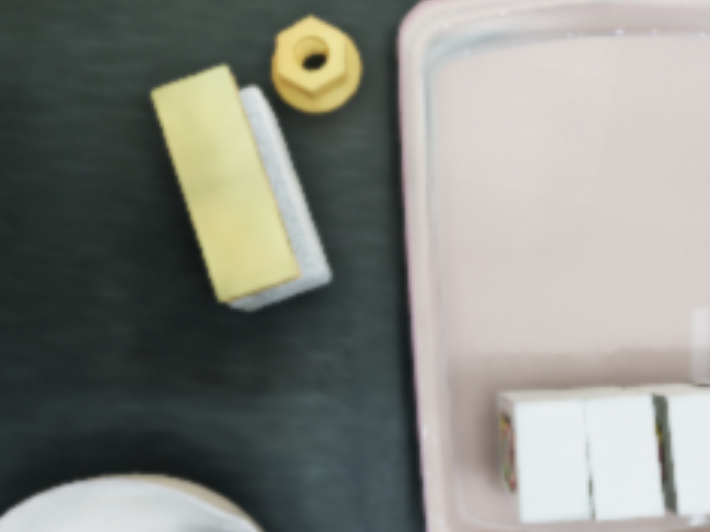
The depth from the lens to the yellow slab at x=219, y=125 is 19.9 cm.
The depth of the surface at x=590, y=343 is 20.4 cm.
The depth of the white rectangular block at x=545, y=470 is 16.5 cm.
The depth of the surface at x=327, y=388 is 21.5 cm.
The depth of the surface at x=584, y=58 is 22.0 cm.
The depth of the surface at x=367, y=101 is 22.9 cm.
